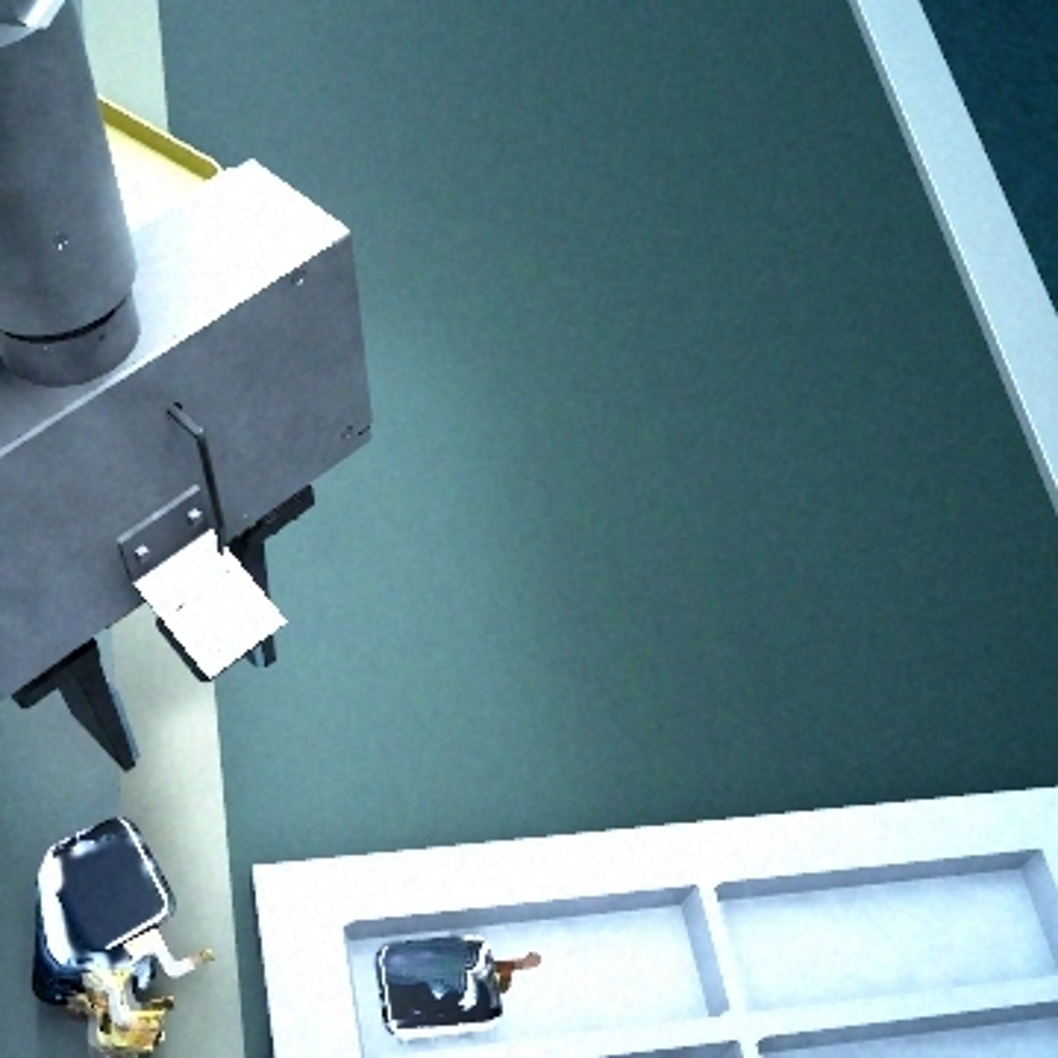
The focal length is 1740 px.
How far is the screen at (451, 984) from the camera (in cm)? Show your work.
Real size ≈ 5.2 cm
Endpoints: (379, 992), (510, 978)
Size in pixels = √((510 - 379)² + (992 - 978)²) = 132 px
Distance from the camera = focal length × real size / size in pixels = 1740 × 5.2 / 132 = 68.5 cm
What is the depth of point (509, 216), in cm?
91.6
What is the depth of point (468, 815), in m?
0.72
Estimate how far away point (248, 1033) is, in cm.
65.9
